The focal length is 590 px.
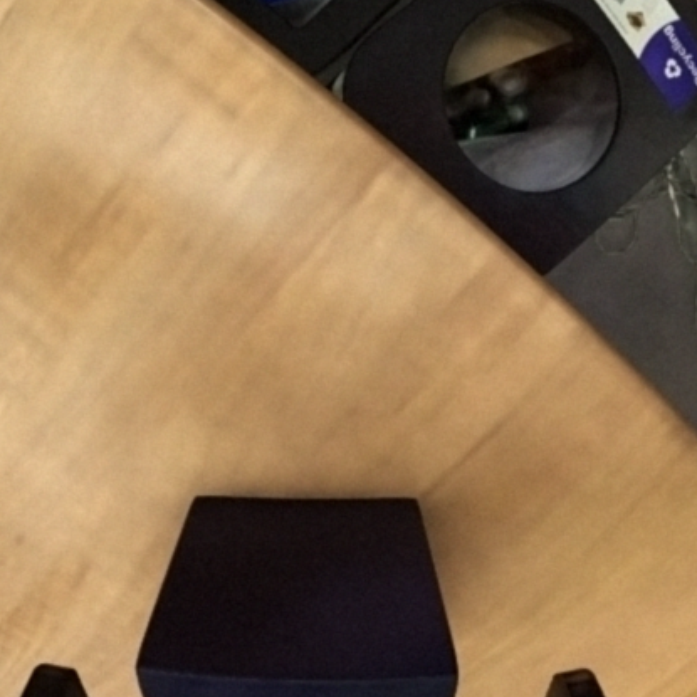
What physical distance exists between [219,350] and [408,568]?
0.055 m

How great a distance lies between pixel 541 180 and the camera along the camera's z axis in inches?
28.30

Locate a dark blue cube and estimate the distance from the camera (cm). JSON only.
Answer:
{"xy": [274, 630], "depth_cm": 8.9}

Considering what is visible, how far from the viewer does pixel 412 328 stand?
0.375 ft

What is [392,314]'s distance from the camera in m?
0.113

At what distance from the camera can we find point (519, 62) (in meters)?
0.712

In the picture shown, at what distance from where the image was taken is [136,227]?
105 mm

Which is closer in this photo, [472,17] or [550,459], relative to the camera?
[550,459]

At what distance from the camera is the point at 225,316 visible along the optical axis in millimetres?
112

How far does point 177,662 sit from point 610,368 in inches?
3.97

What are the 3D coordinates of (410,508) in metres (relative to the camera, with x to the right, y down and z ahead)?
(0.013, 0.034, 0.123)

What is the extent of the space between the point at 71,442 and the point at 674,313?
1.341 m

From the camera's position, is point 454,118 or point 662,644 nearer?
point 662,644

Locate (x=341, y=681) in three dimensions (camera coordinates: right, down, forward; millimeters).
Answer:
(-1, 50, 79)

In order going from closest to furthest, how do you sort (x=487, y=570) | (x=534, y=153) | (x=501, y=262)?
(x=501, y=262) < (x=487, y=570) < (x=534, y=153)

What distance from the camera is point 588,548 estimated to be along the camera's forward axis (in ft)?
0.450

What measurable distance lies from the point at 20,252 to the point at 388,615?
97 mm

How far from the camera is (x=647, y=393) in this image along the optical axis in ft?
0.403
